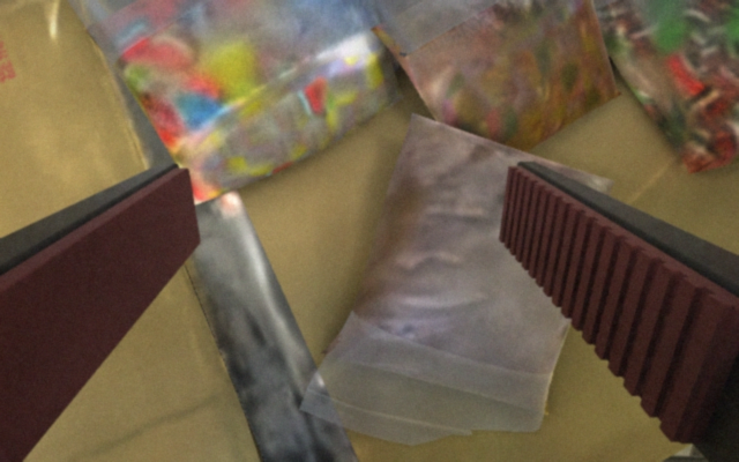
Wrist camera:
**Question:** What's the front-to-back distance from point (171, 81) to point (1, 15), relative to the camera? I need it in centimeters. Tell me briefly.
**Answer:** by 7.7 cm

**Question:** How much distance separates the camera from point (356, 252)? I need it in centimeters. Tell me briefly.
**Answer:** Depth: 24.5 cm.

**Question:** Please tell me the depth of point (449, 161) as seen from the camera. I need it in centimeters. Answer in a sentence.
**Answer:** I'd say 19.6 cm.

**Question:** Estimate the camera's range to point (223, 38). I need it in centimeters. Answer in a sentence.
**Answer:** It's 20.6 cm away.

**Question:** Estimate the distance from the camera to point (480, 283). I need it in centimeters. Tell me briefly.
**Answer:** About 18.9 cm from the camera.

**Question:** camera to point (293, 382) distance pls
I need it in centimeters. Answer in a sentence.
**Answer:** I'd say 23.7 cm.

